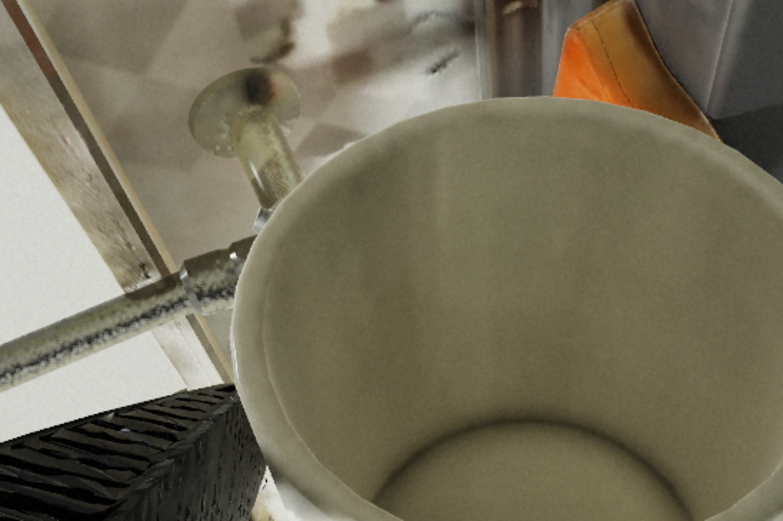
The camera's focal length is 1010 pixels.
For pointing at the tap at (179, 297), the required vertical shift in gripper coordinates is down.
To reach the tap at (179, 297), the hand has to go left.
